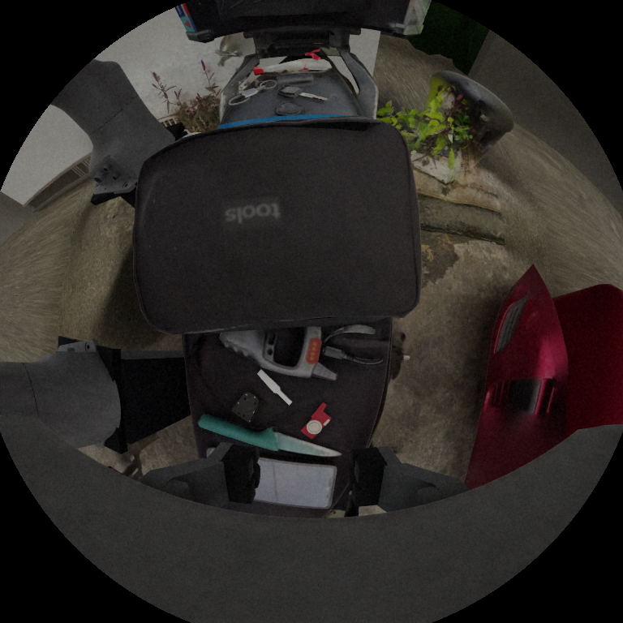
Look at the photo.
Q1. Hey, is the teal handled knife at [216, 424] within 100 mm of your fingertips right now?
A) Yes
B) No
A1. B)

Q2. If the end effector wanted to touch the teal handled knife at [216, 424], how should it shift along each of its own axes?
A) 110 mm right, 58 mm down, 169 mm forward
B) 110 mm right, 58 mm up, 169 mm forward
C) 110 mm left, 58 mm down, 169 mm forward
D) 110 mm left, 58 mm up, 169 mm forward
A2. C)

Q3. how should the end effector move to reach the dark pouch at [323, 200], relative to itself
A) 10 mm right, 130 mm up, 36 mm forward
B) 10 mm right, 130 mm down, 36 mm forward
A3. A)

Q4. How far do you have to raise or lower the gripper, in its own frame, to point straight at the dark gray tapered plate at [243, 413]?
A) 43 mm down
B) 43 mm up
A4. A)

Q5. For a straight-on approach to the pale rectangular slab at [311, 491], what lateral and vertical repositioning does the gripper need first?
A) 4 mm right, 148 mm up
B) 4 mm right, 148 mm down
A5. B)

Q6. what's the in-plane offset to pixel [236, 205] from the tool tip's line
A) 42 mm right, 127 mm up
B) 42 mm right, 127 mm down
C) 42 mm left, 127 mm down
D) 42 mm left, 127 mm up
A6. D)

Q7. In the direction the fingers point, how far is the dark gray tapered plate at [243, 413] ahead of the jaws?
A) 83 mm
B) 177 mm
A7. B)

